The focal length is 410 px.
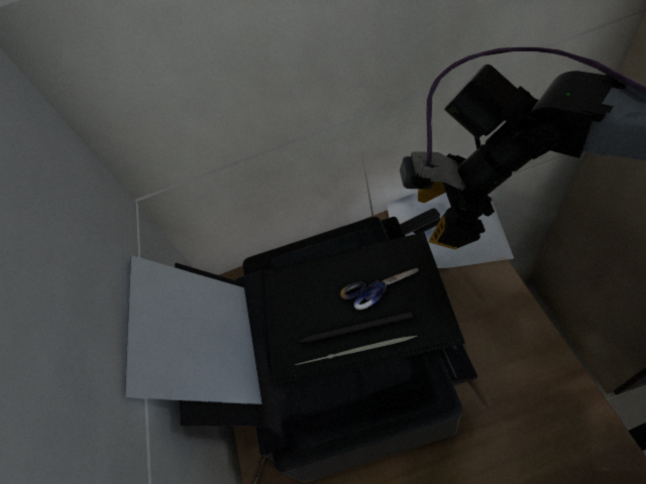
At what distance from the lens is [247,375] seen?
63.2 centimetres

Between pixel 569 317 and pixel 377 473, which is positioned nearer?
pixel 377 473

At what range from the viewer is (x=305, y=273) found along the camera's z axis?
72.9 centimetres

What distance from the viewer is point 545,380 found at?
688mm

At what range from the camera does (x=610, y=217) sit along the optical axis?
1018 mm

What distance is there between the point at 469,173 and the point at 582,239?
0.81 m

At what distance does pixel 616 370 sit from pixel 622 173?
2.061ft

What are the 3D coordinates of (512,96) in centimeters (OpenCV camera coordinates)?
(22.3, -17.2, 48.4)

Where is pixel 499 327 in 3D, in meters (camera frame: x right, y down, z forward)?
(0.323, 0.156, 0.753)

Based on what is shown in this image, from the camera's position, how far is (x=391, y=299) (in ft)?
2.19

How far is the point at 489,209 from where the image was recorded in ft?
1.84

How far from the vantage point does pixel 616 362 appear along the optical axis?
119.5cm

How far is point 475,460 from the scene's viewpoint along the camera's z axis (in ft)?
2.12

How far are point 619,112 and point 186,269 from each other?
1.981ft

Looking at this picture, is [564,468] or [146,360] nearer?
[146,360]

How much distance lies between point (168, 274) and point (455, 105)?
0.47 meters

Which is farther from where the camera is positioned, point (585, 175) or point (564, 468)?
point (585, 175)
